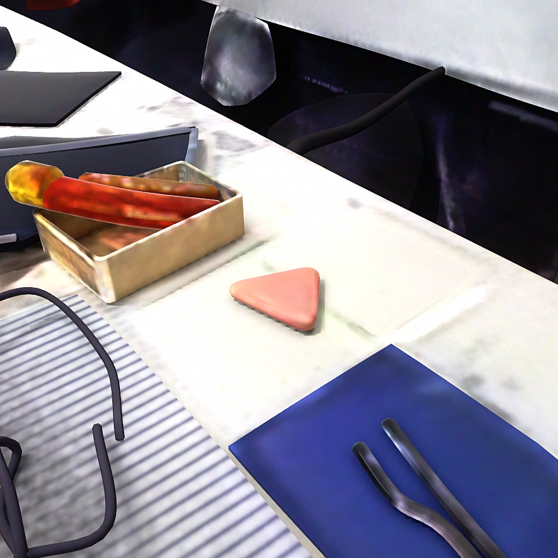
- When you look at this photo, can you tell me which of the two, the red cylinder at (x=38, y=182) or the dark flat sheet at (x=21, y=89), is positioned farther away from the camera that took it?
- The dark flat sheet.
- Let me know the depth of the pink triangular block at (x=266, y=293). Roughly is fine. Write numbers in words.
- Ten inches.
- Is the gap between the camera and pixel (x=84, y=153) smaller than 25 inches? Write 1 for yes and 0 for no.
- 1
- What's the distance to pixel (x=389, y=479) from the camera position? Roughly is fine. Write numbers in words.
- Seven inches.
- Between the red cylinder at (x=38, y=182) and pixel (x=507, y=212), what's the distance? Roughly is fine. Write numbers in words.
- Thirty-six inches.
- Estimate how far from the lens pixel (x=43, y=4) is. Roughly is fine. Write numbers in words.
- Fifty-two inches.
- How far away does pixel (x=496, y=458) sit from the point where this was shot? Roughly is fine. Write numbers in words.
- Eight inches.
